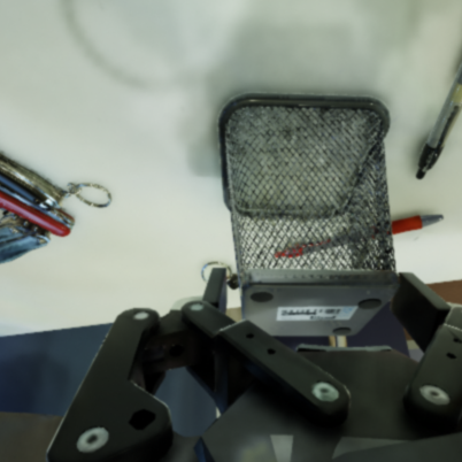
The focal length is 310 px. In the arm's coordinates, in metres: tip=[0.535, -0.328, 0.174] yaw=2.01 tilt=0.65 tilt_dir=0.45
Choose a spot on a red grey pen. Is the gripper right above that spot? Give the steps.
Red grey pen: pixel (395, 226)
Spot straight below the gripper: (297, 166)
Gap right in the image ≈ 0.088 m
Gap up in the image ≈ -0.052 m
Image right, in the arm's axes = (cos(yaw), sin(yaw)) = (cos(2.01), sin(2.01)) = (-0.425, 0.905)
Image up, in the arm's axes = (-sin(yaw), cos(yaw)) = (-0.905, -0.425)
Move = gap right * image right + gap up * image up = 0.088 * (-0.425, 0.905) + (-0.052) * (-0.905, -0.425) = (0.010, 0.102) m
Target = tip + move = (0.535, -0.328) + (0.010, 0.102) = (0.545, -0.226) m
Length of the move = sqrt(0.010^2 + 0.102^2) = 0.102 m
Lined up (within 0.02 m)? 0.102 >= 0.02, so no
